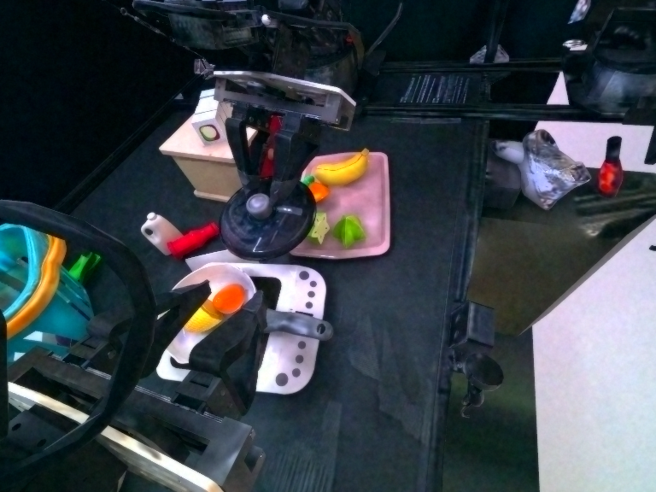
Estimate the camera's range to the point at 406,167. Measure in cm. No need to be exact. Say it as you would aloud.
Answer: fifty centimetres
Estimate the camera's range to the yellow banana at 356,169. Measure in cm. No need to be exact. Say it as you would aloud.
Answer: forty-seven centimetres
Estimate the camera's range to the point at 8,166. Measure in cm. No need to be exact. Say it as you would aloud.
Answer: fifty-one centimetres
